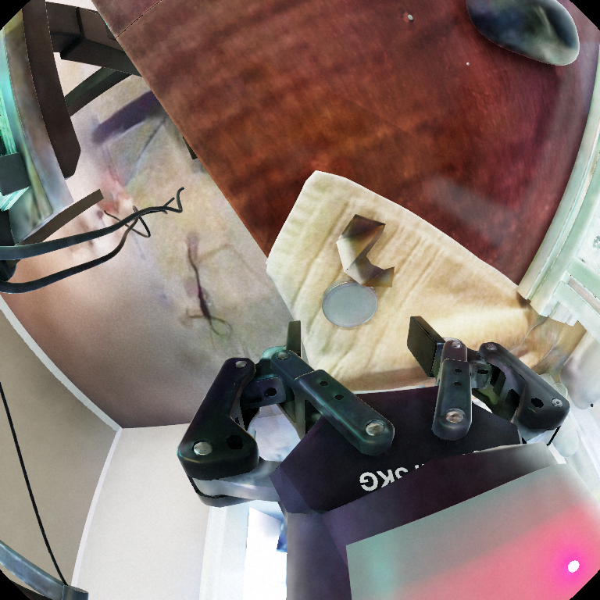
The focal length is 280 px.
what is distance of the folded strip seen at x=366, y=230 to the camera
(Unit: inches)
It's 6.8 inches away.

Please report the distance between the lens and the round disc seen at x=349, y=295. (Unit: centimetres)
Roughly 20.1 centimetres from the viewpoint.

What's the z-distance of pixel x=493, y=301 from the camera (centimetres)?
Roughly 21.0 centimetres from the viewpoint.

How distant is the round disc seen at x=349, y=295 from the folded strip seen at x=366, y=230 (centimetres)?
My estimate is 5.0 centimetres.

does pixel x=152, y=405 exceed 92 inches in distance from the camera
no

